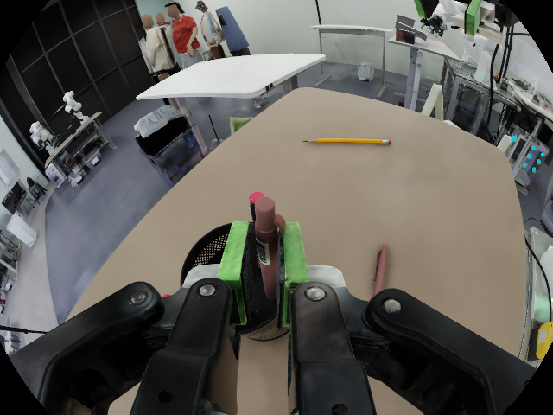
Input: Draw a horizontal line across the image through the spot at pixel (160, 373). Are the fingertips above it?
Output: Yes
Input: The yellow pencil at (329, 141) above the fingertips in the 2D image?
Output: Yes
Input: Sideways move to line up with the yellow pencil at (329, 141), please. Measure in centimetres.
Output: 9.8 centimetres right
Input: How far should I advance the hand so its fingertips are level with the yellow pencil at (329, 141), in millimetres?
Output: Around 290 millimetres
